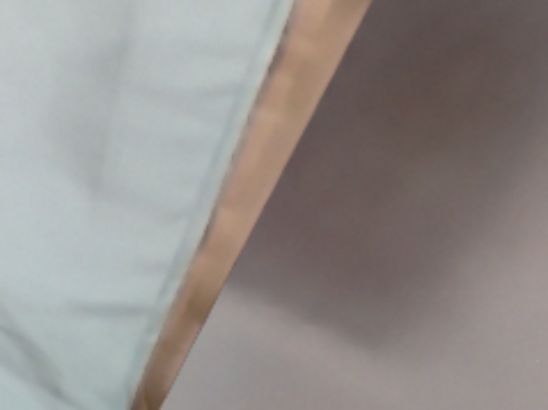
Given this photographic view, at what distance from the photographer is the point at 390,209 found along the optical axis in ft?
3.342

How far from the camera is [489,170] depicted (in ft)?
3.158

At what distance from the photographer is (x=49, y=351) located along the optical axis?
48.0 cm

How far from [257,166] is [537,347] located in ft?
2.472

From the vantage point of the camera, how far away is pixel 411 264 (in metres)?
1.052

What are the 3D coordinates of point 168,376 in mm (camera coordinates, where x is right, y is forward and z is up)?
(-49, 468, -80)

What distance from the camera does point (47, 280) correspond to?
45.0 centimetres

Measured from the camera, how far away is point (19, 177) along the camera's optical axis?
0.417 meters

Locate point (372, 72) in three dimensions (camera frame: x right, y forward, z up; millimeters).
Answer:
(86, 934, 120)

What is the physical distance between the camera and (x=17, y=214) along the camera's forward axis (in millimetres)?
430

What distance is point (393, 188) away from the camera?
100.3 centimetres

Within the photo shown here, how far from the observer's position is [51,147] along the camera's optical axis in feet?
1.318

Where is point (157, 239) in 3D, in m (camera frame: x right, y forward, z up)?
(-0.048, 0.415, -0.014)
